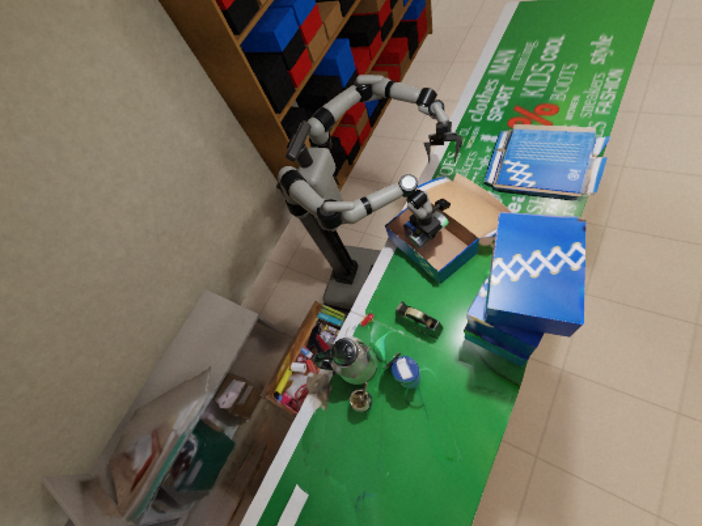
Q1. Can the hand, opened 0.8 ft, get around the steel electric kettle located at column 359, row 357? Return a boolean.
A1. true

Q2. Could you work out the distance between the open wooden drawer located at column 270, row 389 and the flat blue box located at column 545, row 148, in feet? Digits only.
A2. 5.1

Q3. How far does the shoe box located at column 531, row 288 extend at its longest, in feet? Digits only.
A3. 1.1

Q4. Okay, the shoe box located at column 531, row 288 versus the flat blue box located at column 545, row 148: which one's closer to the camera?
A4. shoe box

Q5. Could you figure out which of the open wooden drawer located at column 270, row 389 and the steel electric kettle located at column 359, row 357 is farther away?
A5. open wooden drawer

